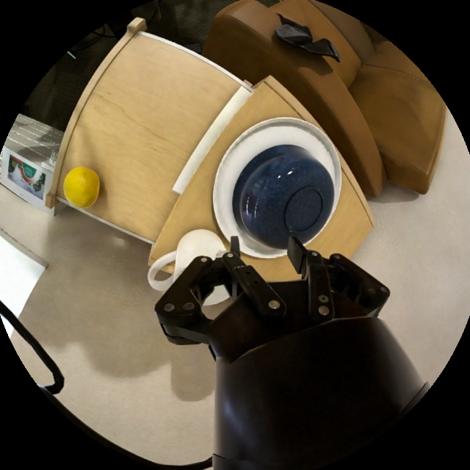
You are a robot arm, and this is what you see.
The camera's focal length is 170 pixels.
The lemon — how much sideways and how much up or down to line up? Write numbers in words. left ten inches, up two inches
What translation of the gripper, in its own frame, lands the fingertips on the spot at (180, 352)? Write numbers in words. left five inches, down ten inches, forward zero inches
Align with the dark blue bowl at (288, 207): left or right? right
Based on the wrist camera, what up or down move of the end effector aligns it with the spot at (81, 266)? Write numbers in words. down four inches
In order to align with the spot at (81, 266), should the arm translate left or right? left
